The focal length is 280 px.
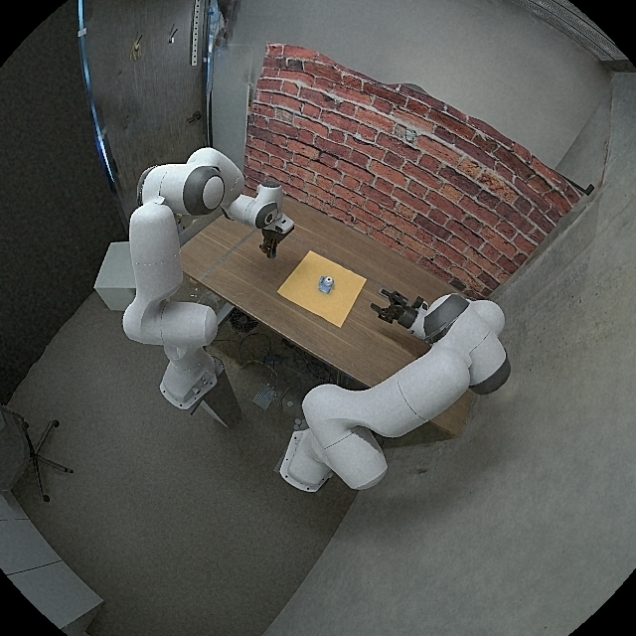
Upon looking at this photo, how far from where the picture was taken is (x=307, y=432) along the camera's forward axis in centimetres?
78.6

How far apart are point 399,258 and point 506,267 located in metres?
0.556

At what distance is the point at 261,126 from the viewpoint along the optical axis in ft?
4.021

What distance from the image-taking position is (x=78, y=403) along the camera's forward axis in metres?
1.423

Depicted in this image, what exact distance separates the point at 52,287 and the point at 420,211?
2.495m

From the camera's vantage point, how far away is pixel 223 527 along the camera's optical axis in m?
1.284

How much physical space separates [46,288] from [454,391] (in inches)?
96.12

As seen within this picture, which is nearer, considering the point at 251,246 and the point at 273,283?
the point at 273,283

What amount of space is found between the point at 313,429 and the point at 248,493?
1.273 m

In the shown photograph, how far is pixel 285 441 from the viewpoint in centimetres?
164.2

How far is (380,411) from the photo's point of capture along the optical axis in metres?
0.465

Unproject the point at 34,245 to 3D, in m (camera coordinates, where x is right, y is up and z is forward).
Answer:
(-1.898, 0.482, 1.124)

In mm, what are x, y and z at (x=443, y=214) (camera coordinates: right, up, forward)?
(572, 472, 1121)

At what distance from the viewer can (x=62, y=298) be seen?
1.539 metres

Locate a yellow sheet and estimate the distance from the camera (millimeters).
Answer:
(334, 303), 1172 millimeters

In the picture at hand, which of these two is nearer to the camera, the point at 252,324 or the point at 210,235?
the point at 210,235

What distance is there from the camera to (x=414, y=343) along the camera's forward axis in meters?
1.144

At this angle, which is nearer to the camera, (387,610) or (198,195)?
(198,195)
